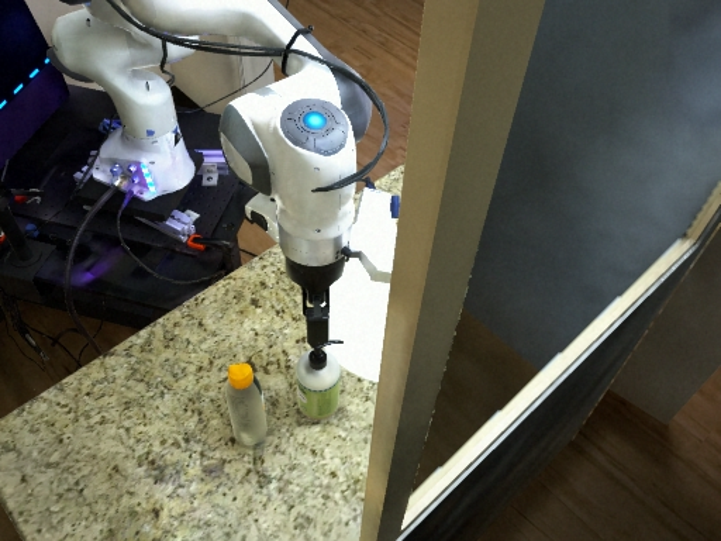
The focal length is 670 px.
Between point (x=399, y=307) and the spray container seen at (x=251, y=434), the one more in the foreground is point (x=399, y=307).
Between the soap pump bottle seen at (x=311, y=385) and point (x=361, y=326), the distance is 36 centimeters.
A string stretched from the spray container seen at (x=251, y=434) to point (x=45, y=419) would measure 34 centimeters.
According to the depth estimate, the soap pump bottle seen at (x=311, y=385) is 99 centimeters from the camera.
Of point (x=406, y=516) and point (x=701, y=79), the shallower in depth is point (x=701, y=79).
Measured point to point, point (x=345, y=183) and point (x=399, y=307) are 27 centimeters apart.
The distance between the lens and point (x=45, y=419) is 106 centimeters.
